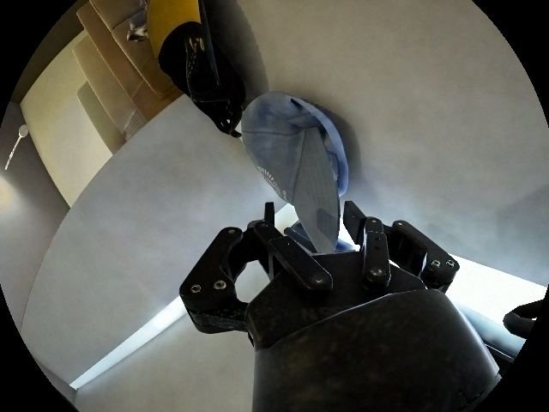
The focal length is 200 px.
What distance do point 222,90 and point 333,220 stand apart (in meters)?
0.234

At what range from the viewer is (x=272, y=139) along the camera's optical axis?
0.212 metres

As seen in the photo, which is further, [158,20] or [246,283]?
[246,283]

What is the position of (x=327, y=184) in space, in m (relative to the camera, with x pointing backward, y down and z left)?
(-0.169, -0.019, -0.047)

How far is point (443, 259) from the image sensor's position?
74 mm

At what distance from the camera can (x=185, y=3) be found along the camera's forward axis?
13.2cm

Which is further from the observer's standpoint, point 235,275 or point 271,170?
point 271,170

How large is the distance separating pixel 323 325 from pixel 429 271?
76mm

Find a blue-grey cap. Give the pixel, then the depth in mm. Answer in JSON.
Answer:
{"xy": [274, 145], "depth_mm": 214}

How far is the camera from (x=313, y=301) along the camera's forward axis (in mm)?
66

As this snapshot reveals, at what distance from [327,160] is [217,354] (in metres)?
0.376

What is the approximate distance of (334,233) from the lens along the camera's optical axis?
0.168 metres

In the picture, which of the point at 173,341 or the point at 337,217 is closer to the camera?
the point at 337,217

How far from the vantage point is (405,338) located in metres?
0.024

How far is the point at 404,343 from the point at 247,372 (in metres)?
0.308

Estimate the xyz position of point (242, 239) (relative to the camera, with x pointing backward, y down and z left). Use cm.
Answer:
(-11.6, 2.0, 1.9)

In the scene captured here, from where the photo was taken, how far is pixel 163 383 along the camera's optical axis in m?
0.264

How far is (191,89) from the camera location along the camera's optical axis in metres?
0.246
